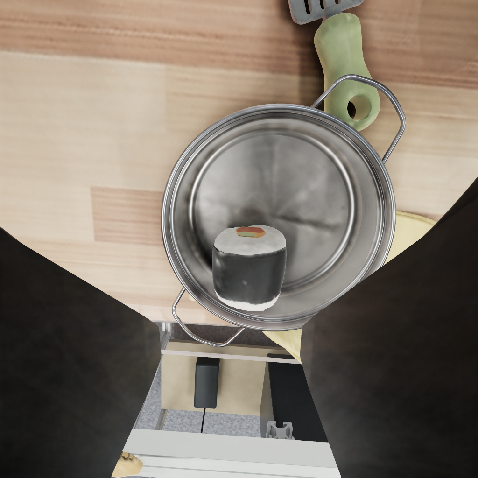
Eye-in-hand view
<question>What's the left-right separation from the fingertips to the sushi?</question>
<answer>Right by 13 millimeters</answer>
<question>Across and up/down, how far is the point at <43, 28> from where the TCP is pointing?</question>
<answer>Left by 86 millimeters / up by 110 millimeters</answer>
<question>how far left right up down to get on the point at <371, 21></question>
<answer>Right by 62 millimeters / up by 112 millimeters</answer>
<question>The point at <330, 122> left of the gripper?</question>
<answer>No</answer>
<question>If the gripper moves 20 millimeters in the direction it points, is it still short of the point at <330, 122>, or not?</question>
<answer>Yes</answer>
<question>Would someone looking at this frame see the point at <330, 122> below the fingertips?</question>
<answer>No</answer>
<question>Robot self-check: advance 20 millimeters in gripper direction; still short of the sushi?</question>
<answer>Yes</answer>
